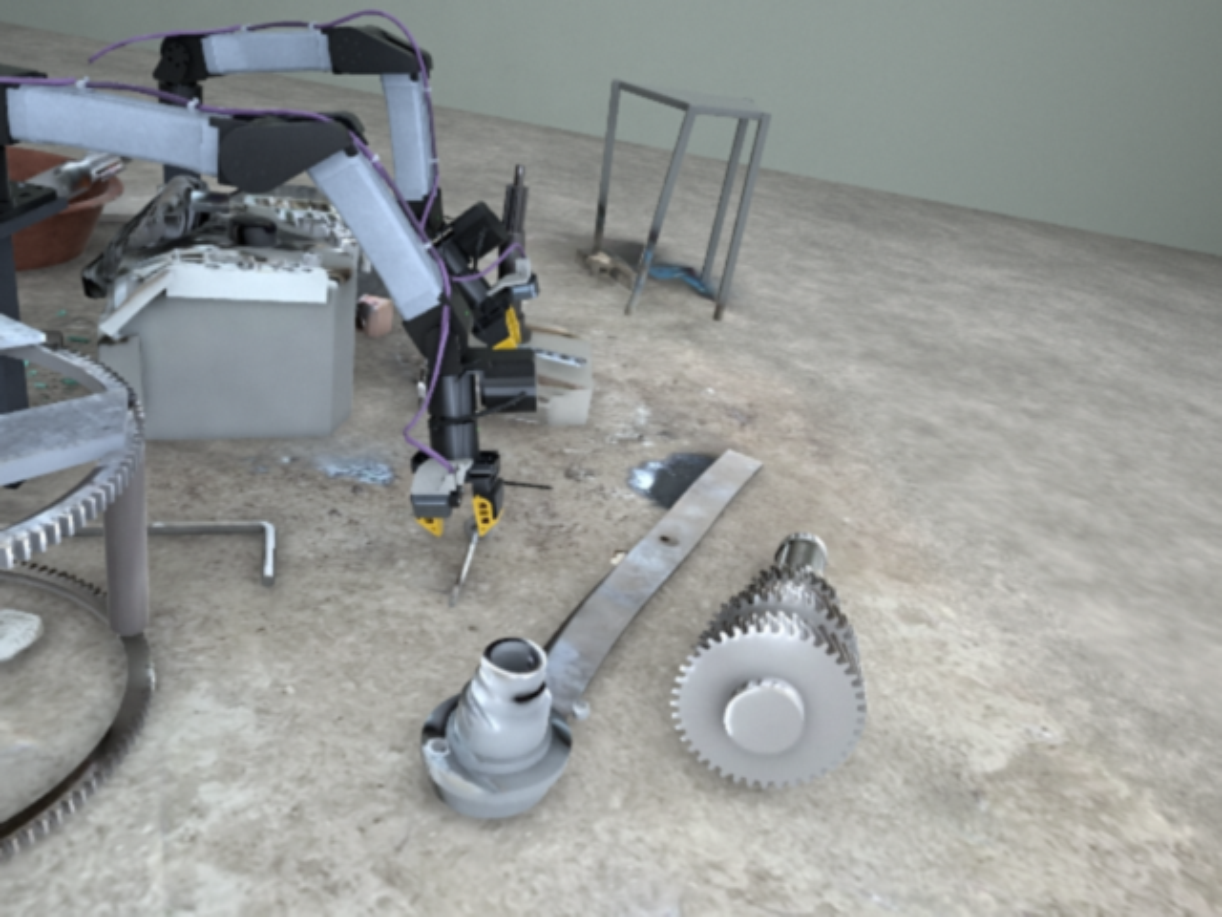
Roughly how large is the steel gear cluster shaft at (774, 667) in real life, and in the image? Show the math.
True size ≈ 19.0 cm
Endpoints: (670, 703), (856, 639)
Size in pixels = √((856 - 670)² + (703 - 639)²) = 197 px
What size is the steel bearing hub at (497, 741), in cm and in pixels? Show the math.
True size ≈ 13.3 cm
Endpoints: (445, 803), (546, 685)
Size in pixels = √((546 - 445)² + (803 - 685)²) = 155 px
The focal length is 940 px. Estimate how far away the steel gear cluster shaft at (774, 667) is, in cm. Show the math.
Distance = focal length × true size / size in pixels = 940 × 19.0 / 197 = 90.7 cm
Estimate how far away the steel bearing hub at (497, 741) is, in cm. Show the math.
Distance = focal length × true size / size in pixels = 940 × 13.3 / 155 = 80.7 cm
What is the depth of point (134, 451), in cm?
72.7
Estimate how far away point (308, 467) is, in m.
1.257
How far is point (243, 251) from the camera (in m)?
1.273
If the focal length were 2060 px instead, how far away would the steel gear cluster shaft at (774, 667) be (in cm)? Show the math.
Distance = focal length × true size / size in pixels = 2060 × 19.0 / 197 = 198.7 cm
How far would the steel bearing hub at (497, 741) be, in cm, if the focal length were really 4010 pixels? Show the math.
Distance = focal length × true size / size in pixels = 4010 × 13.3 / 155 = 344.1 cm
